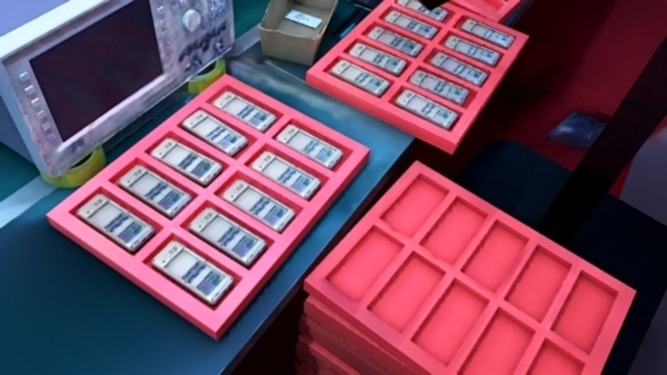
Work out which of the crumpled plastic bag seen at (575, 123) and the empty red tray seen at (403, 264) is closer to the camera. Tell me briefly. That's the empty red tray.
quick q: the spot at pixel (280, 325) under 110 inches from the cam? True or false? True.
How far from the camera would you say the spot at pixel (196, 307) is? Tell me briefly. Somewhere near 28.4 inches.
From the camera, how far is the silver-white phone seen at (246, 202)? Tell me briefly. Estimated at 33.2 inches.
Estimate how far from the lens the spot at pixel (662, 255) is. Tell me briefly. I'd estimate 57.6 inches.
Please report how much more distance separates the camera from the spot at pixel (531, 20) than from the spot at pixel (286, 28). Tell me briefly. About 54.7 inches.
